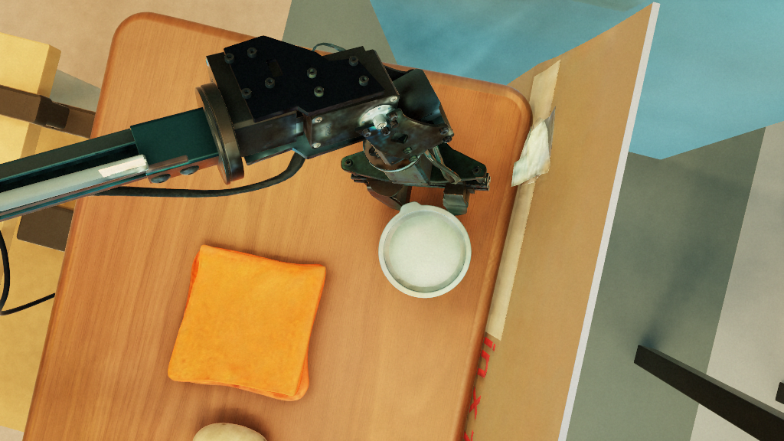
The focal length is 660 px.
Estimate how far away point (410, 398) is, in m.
0.520
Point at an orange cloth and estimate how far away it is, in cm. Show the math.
Pixel: (240, 296)
Endpoints: (236, 388), (258, 256)
Apparent size = √((258 − 236)² + (388 − 256)²) = 134 px
Physical size ≈ 10.4 cm
Distance = focal length × physical size ÷ apparent size = 660 × 10.4 ÷ 134 = 51.2 cm
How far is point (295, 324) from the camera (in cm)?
51.4
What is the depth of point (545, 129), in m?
0.482
